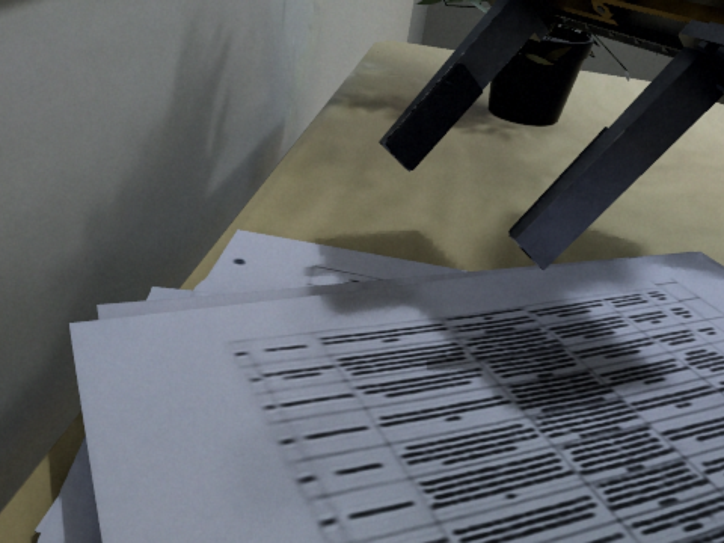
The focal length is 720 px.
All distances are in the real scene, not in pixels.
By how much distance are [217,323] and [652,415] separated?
0.552ft

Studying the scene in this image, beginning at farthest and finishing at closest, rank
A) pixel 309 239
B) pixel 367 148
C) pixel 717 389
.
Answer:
1. pixel 367 148
2. pixel 309 239
3. pixel 717 389

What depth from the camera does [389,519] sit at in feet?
0.691

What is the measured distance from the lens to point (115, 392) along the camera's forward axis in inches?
9.43

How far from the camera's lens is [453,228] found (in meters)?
0.447

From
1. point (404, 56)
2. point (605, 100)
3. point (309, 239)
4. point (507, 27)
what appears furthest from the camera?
point (404, 56)

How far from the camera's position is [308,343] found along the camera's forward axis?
28.1cm

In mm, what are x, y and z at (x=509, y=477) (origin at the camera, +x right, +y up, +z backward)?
(47, -66, -234)

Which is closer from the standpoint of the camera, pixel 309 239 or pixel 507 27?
pixel 507 27

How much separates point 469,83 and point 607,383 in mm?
153

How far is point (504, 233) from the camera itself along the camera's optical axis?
1.481ft

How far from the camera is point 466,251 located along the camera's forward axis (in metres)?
0.422

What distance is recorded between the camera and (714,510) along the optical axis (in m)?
0.235

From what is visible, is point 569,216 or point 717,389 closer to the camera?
point 569,216

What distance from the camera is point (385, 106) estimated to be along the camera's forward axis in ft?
2.166

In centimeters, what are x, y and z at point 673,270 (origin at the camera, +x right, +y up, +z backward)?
(16.2, 0.0, -38.5)

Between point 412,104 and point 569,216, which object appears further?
point 412,104

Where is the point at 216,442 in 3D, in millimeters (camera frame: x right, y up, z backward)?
(-47, -55, -227)

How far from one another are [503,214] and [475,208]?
18mm

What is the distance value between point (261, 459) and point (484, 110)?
53.2 cm

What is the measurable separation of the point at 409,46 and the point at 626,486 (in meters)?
0.757

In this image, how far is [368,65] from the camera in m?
0.790

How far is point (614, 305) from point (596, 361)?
53 millimetres
